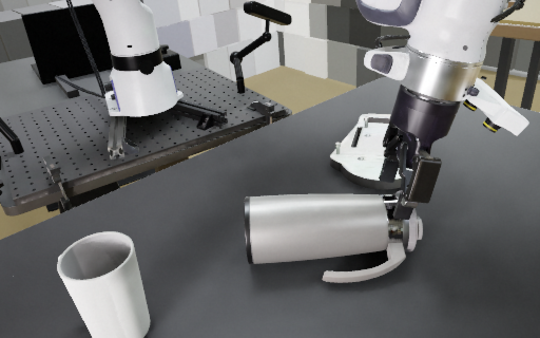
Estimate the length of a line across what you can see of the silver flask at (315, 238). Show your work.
True size ≈ 22.4 cm
Edge pixels: (244, 239), (409, 237)
Size in the image = √((409 − 244)² + (239 − 237)²) = 165 px
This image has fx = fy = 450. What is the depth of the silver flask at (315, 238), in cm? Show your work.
Depth = focal length × true size ÷ size in the image = 450 × 22.4 ÷ 165 = 61.1 cm
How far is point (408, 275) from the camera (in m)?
0.616
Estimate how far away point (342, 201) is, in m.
0.623
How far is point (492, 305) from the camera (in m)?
0.561
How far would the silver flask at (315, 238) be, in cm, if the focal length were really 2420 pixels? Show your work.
Depth = focal length × true size ÷ size in the image = 2420 × 22.4 ÷ 165 = 328.5 cm
